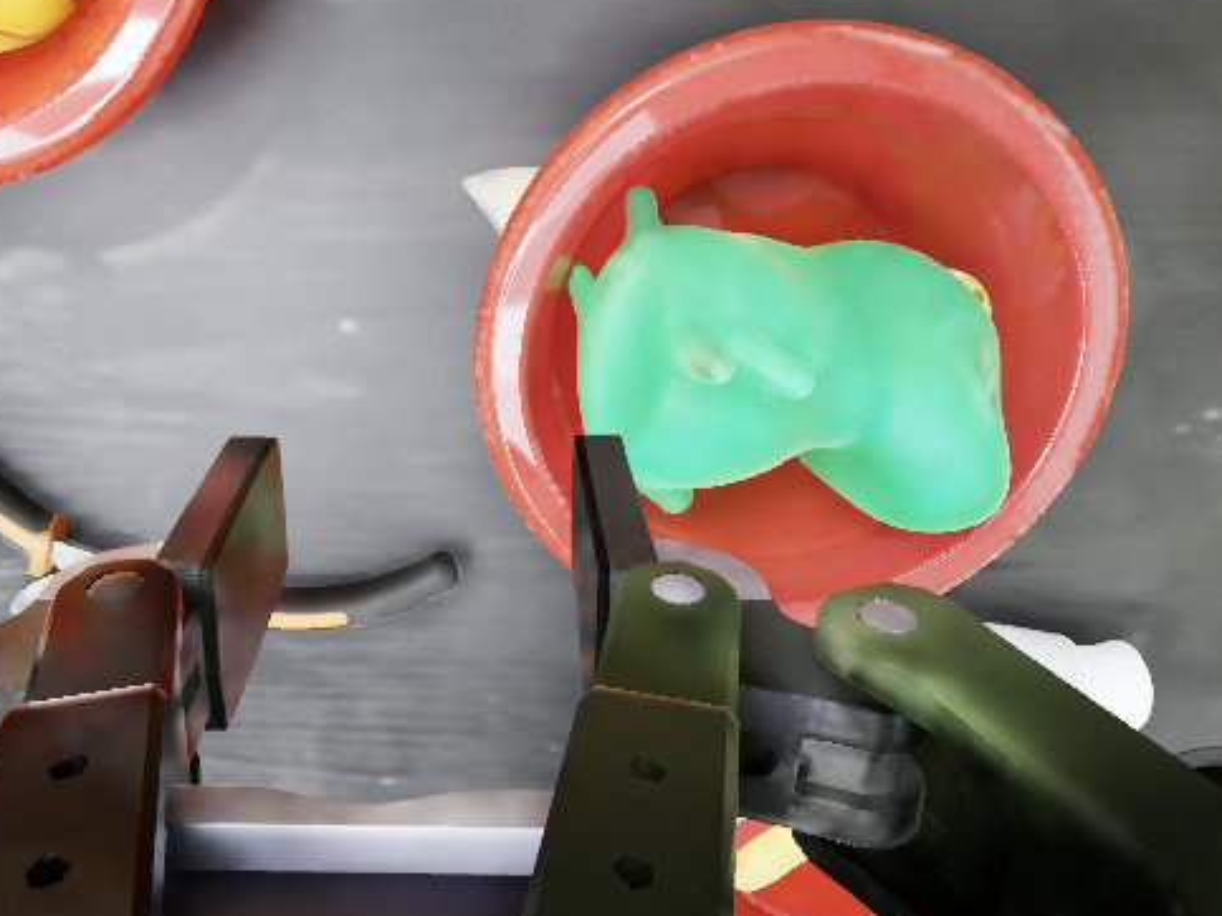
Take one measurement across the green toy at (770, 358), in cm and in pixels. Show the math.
Physical size ≈ 10.9 cm
Edge pixels: (577, 344), (999, 375)
Size in pixels = √((999 − 577)² + (375 − 344)²) = 423 px
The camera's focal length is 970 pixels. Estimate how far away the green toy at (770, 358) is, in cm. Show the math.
Depth = focal length × physical size ÷ size in pixels = 970 × 10.9 ÷ 423 = 25.0 cm
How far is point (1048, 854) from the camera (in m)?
0.070
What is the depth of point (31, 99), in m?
0.240
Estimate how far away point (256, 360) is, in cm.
31.8
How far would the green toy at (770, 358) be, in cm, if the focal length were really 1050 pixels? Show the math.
Depth = focal length × physical size ÷ size in pixels = 1050 × 10.9 ÷ 423 = 27.1 cm
